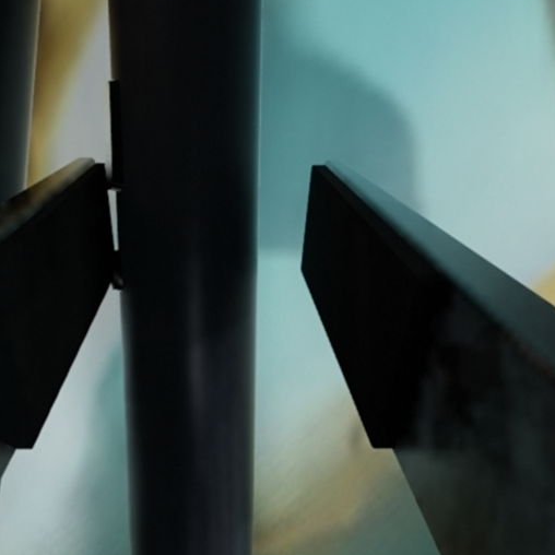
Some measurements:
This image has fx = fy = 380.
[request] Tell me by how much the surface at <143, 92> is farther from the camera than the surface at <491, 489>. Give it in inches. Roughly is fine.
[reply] 1 inch
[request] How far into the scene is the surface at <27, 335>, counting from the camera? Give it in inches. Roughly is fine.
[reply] 2 inches
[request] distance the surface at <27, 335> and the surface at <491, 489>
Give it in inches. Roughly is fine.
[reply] 2 inches
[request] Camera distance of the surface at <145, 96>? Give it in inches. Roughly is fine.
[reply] 3 inches
